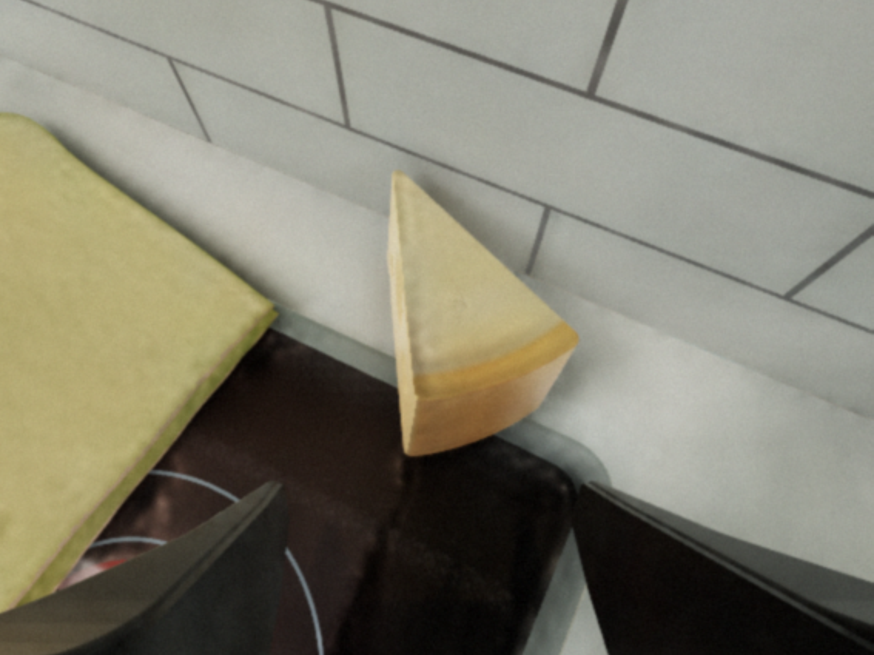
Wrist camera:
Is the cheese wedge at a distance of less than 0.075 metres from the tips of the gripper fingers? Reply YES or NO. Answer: YES
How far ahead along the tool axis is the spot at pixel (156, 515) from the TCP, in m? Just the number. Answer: 0.020
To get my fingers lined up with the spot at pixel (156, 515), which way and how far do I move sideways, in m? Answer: left 0.061
